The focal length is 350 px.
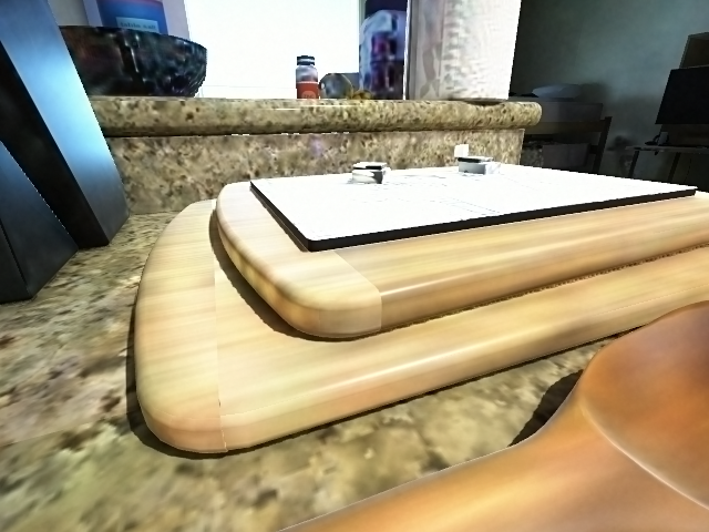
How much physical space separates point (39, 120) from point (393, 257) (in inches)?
8.15

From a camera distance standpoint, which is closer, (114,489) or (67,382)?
(114,489)

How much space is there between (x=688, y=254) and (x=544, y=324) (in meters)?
0.138

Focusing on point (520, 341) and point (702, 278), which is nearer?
point (520, 341)

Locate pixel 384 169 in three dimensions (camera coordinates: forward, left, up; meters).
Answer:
(0.302, -0.027, 0.084)

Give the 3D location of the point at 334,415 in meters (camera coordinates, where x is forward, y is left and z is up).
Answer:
(0.105, 0.006, -0.045)

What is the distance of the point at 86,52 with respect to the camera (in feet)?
1.151

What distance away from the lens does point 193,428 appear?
0.092 meters

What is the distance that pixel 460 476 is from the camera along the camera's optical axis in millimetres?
67

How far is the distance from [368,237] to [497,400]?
85 mm

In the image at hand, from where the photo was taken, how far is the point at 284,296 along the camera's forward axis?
12.4 cm

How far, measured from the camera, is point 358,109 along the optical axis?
414 mm

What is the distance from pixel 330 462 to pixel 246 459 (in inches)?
0.94

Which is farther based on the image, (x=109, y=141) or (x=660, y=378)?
(x=109, y=141)

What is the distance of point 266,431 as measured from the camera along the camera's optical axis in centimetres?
9.7

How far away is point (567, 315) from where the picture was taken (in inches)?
5.39

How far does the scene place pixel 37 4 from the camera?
209mm

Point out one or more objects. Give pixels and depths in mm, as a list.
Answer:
- smaller wooden cutting board (458, 263): 142 mm
- white board (527, 194): 241 mm
